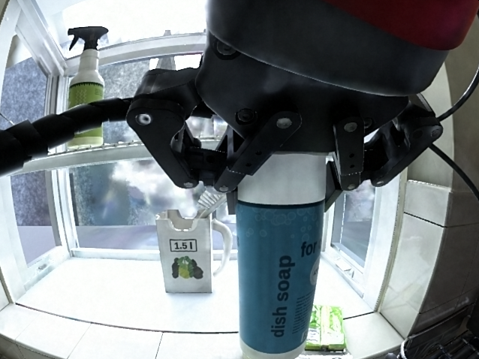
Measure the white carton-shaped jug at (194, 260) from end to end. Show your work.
Physical span ≈ 17.8 cm
Edge pixels: (193, 217), (195, 293)
Span in the image = sqrt((195 - 193)^2 + (293 - 217)^2) = 76 px
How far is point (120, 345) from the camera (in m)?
0.32
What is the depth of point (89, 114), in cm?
7.0
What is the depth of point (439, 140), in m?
0.23
